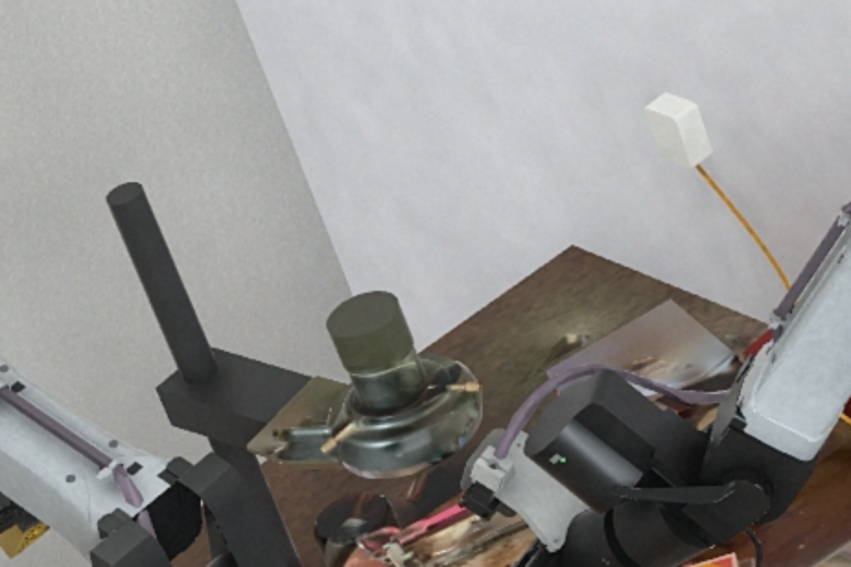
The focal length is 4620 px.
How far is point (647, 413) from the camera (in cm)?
278.0
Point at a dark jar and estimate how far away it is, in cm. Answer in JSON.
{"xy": [361, 532], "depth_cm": 314.7}
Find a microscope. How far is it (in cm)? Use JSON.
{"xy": [402, 396], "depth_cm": 294.4}
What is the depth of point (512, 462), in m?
2.842
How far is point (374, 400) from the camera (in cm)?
294.5
